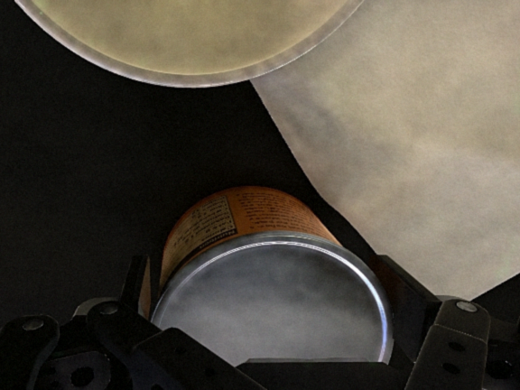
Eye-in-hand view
**Question:** What forward distance along the approach axis separates the fingertips from pixel [406, 4]? (Unit: mm)
**Answer:** 16 mm

**Question:** In the gripper frame, where vertically is pixel [406, 4] compared with the gripper's line of pointing?
a. 104 mm up
b. 104 mm down
**Answer:** a

**Question:** Left or right of the claw is pixel [406, 4]?
a. left
b. right
**Answer:** b

